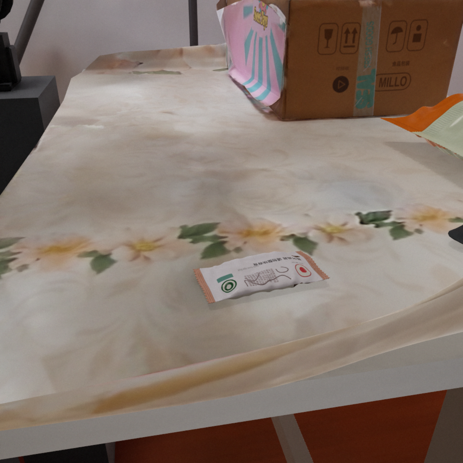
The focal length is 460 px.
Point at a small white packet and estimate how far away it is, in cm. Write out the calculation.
Pixel: (271, 266)
Edges: (200, 286), (315, 263)
Span in the image = sqrt((315 - 200)^2 + (286 - 263)^2) = 117 px
True span ≈ 5.5 cm
Distance = focal length * true span / span in the image = 460 * 5.5 / 117 = 21.6 cm
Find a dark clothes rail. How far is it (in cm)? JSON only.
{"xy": [195, 40], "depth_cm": 91.3}
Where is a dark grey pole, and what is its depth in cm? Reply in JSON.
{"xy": [30, 14], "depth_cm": 95.7}
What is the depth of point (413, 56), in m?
0.436
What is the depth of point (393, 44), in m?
0.426
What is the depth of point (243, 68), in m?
0.580
